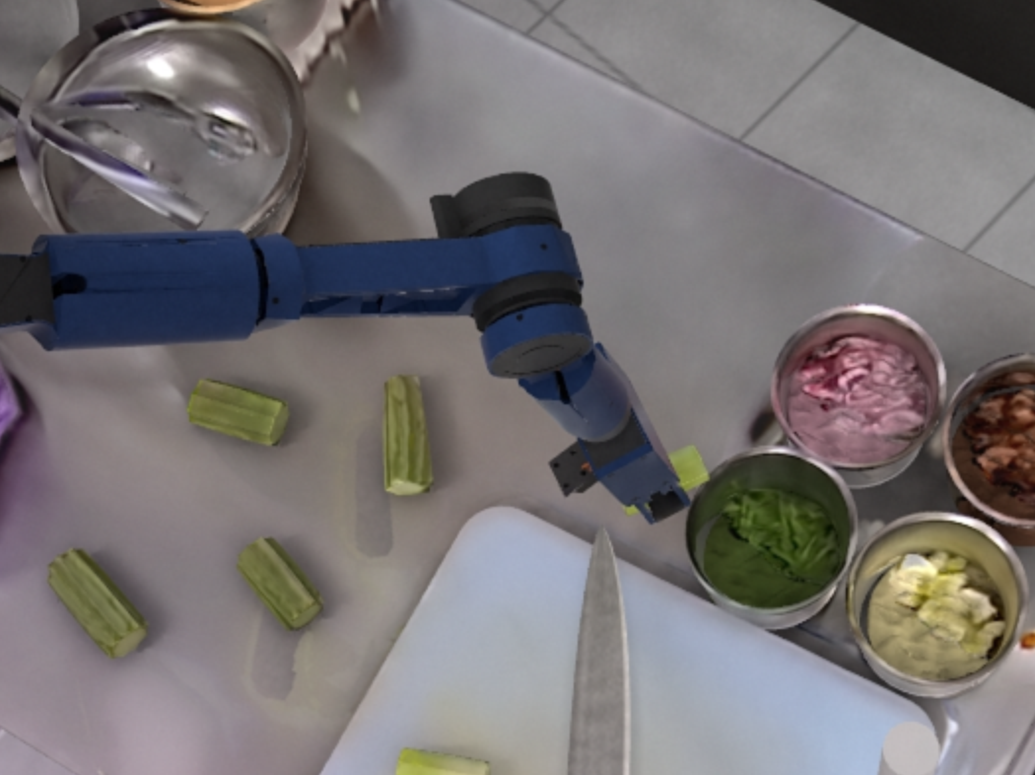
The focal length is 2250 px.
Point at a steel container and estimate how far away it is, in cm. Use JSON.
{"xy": [919, 348], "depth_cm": 168.8}
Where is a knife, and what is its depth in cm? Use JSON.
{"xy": [602, 744], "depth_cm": 163.6}
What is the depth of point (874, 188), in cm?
275.3
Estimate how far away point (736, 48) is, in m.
2.83
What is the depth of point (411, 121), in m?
1.86
